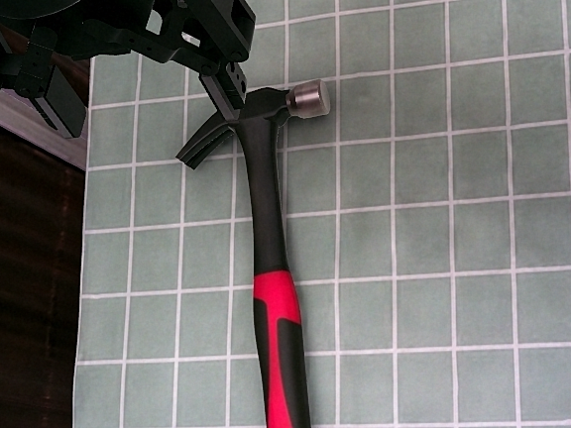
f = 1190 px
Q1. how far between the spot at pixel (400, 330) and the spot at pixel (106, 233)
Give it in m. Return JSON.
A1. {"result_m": 0.229}

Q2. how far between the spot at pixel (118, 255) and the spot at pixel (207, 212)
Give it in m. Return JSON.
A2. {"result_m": 0.072}

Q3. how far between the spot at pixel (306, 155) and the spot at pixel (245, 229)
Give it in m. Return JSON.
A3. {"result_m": 0.065}

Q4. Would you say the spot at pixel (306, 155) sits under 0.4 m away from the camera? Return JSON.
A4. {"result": false}

